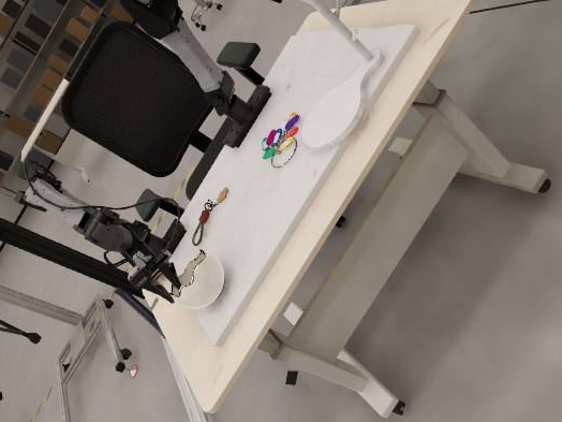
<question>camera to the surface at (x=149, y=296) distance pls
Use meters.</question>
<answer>About 1.34 metres from the camera.</answer>
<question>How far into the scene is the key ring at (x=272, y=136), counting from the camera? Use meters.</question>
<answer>It's about 1.19 metres away.</answer>
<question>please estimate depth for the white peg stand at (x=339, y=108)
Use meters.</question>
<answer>Around 1.02 metres.</answer>
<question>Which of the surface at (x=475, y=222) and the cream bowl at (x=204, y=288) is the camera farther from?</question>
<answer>Looks like the surface at (x=475, y=222).</answer>
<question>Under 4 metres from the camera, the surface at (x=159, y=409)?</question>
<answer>Yes.</answer>
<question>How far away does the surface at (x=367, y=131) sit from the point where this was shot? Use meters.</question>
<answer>I'd say 0.97 metres.</answer>
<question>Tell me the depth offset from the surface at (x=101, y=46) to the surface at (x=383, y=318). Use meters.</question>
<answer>About -0.26 metres.</answer>
